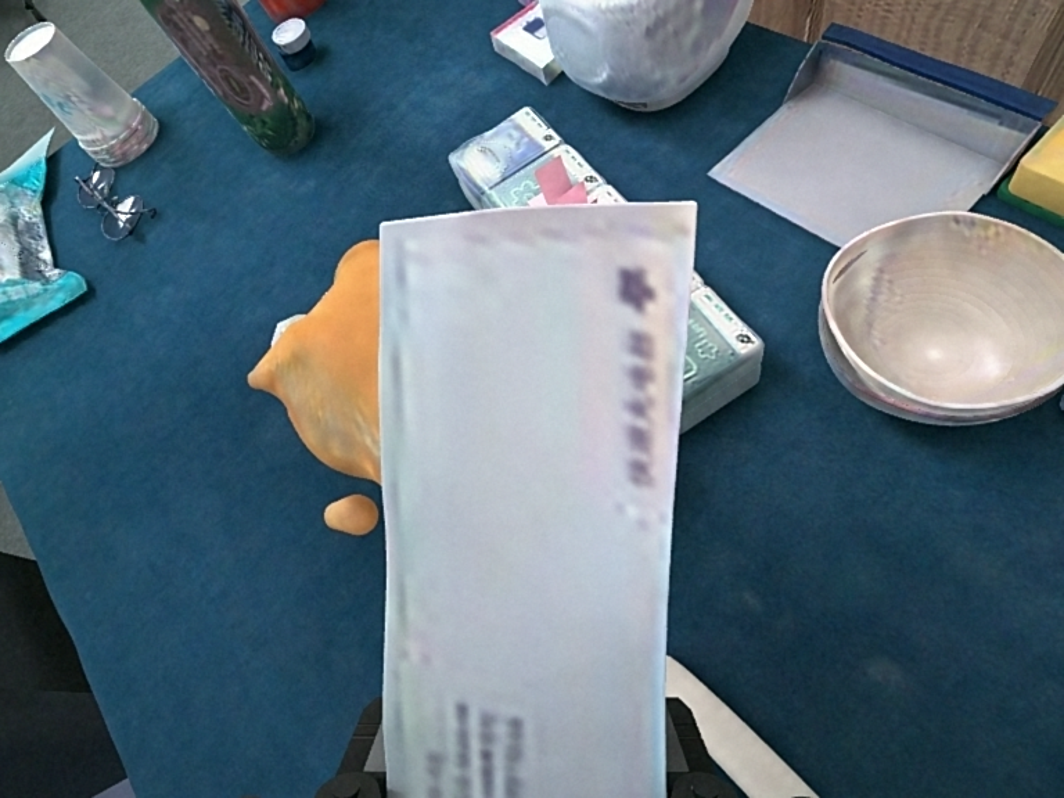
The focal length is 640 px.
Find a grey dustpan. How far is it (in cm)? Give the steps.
Location: (833, 171)
Opposite edges: (789, 88), (982, 193)
Apparent size = sqrt((982 - 789)^2 + (193 - 88)^2) = 220 px
Actual size ≈ 15.6 cm
Distance = focal length * actual size / apparent size = 640 * 15.6 / 220 = 45.4 cm
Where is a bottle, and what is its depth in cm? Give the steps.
Location: (251, 97)
Opposite edges: (206, 85), (263, 41)
Apparent size = sqrt((263 - 206)^2 + (85 - 41)^2) = 72 px
Actual size ≈ 6.1 cm
Distance = focal length * actual size / apparent size = 640 * 6.1 / 72 = 54.2 cm
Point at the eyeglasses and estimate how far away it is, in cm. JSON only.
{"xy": [123, 220], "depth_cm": 62.9}
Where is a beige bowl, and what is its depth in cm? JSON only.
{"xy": [937, 279], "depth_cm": 36.5}
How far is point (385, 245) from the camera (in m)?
0.114
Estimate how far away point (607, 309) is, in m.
0.115
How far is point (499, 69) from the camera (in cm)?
59.3
